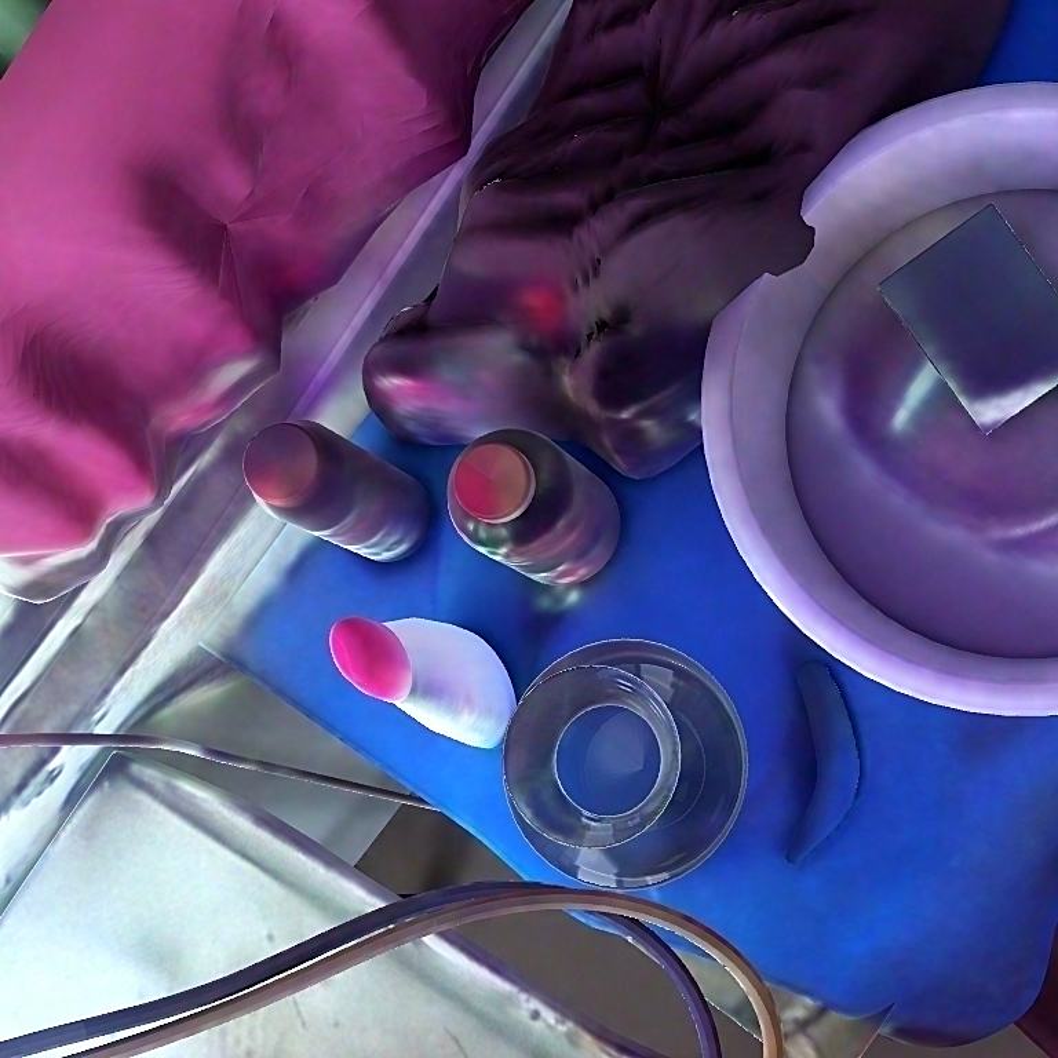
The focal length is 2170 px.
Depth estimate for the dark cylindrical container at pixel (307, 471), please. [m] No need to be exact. About 1.3 metres from the camera.
